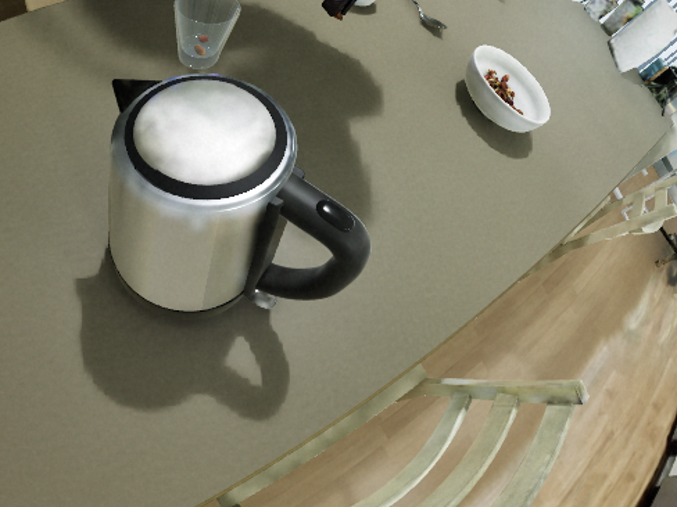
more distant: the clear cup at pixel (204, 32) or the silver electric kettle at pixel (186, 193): the clear cup
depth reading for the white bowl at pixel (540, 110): 632 millimeters
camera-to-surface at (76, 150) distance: 362 millimeters
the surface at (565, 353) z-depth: 1811 millimeters
